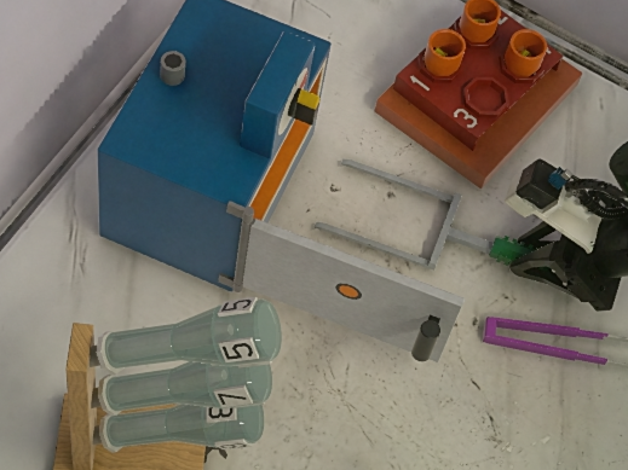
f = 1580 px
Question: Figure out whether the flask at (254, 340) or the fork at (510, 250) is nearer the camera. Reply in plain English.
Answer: Closer: the flask

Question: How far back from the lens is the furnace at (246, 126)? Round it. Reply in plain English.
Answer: 135 centimeters, roughly.

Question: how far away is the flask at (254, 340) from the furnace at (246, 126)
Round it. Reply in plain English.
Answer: Roughly 28 centimeters.

